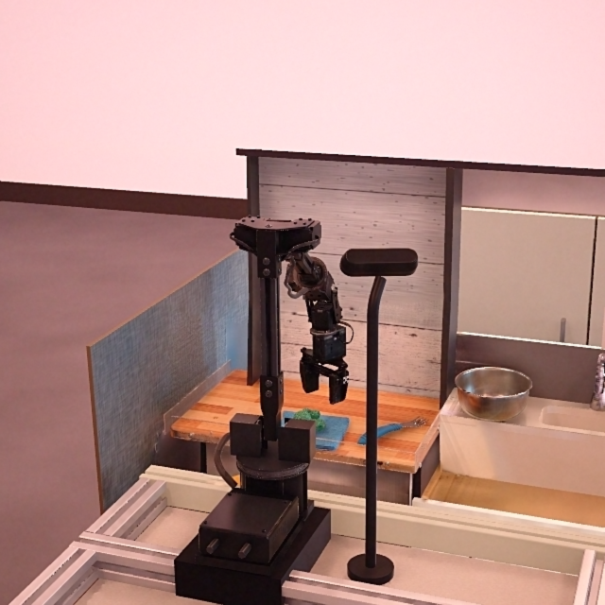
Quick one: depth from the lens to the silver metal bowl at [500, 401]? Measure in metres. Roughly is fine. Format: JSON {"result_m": 1.7}
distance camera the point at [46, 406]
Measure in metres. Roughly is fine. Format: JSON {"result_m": 3.1}
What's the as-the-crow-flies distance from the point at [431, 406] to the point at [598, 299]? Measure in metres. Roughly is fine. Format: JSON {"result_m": 0.6}
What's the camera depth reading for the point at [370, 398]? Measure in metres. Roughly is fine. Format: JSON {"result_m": 1.3}
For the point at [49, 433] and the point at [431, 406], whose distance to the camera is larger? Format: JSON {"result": "point at [49, 433]"}
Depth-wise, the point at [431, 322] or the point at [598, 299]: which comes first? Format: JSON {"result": "point at [431, 322]"}
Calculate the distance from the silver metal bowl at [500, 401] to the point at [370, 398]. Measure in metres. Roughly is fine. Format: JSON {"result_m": 0.4}
